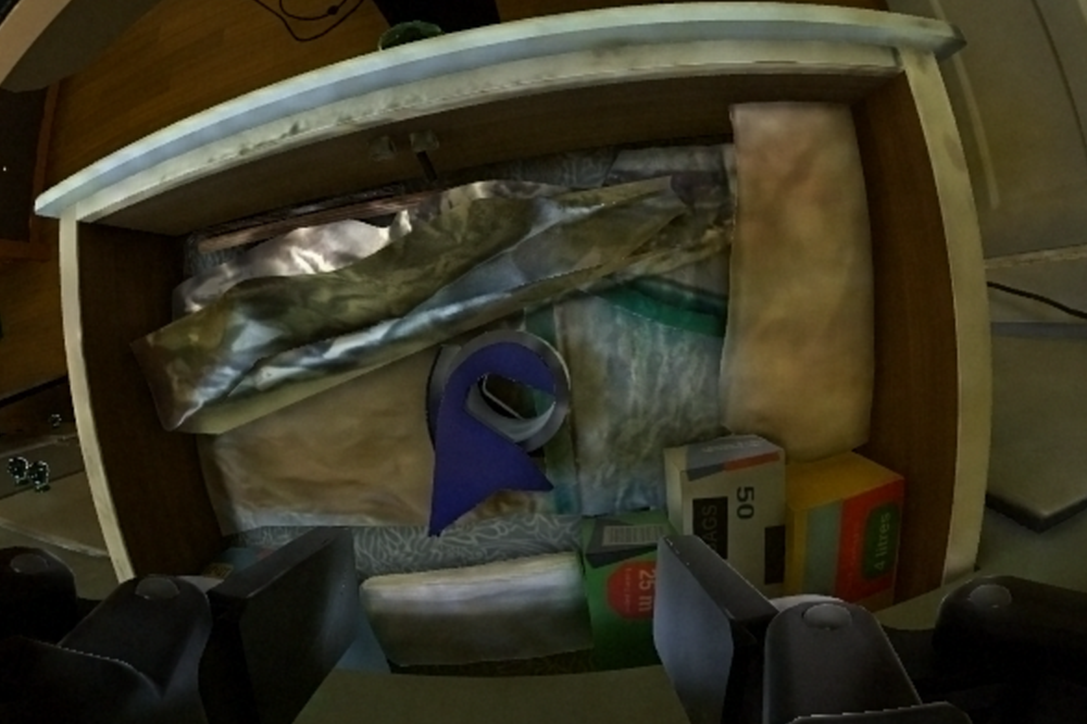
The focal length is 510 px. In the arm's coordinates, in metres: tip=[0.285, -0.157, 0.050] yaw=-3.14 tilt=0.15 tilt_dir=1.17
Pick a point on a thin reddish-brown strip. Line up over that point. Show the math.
Thin reddish-brown strip: at (337, 213)
Where the gripper would land: (541, 439)
Gap right in the picture ≈ -0.107 m
Gap up in the picture ≈ 0.100 m
Picture right, in the arm's axes = (cos(yaw), sin(yaw)) = (cos(-3.14), sin(-3.14)) = (-1.000, -0.002)
Picture up, in the arm's axes = (-sin(yaw), cos(yaw)) = (0.002, -1.000)
Move = gap right × picture right + gap up × picture up = -0.107 × (-1.000, -0.002) + 0.100 × (0.002, -1.000) = (0.107, -0.100) m
Goal = tip + move = (0.285, -0.157) + (0.107, -0.100) = (0.392, -0.257) m
Distance to move = √(0.107² + (-0.100)²) = 0.146 m
Lined up before the move (within 0.02 m)? 0.146 ≥ 0.02, so no
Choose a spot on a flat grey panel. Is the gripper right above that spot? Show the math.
Flat grey panel: at (1050, 439)
Where the gripper would land: (541, 439)
Gap right in the picture ≈ 0.340 m
Gap up in the picture ≈ -0.033 m
Picture right, in the arm's axes = (cos(yaw), sin(yaw)) = (cos(-3.14), sin(-3.14)) = (-1.000, -0.002)
Picture up, in the arm's axes = (-sin(yaw), cos(yaw)) = (0.002, -1.000)
Move = gap right × picture right + gap up × picture up = 0.340 × (-1.000, -0.002) + (-0.033) × (0.002, -1.000) = (-0.340, 0.032) m
Goal = tip + move = (0.285, -0.157) + (-0.340, 0.032) = (-0.055, -0.125) m
Distance to move = √((-0.340)² + 0.032²) = 0.342 m
Lined up (within 0.02 m)? 0.342 ≥ 0.02, so no
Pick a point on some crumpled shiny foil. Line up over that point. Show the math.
Crumpled shiny foil: at (402, 302)
Where the gripper would land: (541, 439)
Gap right in the picture ≈ -0.066 m
Gap up in the picture ≈ 0.054 m
Picture right, in the arm's axes = (cos(yaw), sin(yaw)) = (cos(-3.14), sin(-3.14)) = (-1.000, -0.002)
Picture up, in the arm's axes = (-sin(yaw), cos(yaw)) = (0.002, -1.000)
Move = gap right × picture right + gap up × picture up = -0.066 × (-1.000, -0.002) + 0.054 × (0.002, -1.000) = (0.066, -0.054) m
Goal = tip + move = (0.285, -0.157) + (0.066, -0.054) = (0.351, -0.211) m
Distance to move = √(0.066² + (-0.054)²) = 0.085 m
Lined up before the move (within 0.02 m)? 0.085 ≥ 0.02, so no
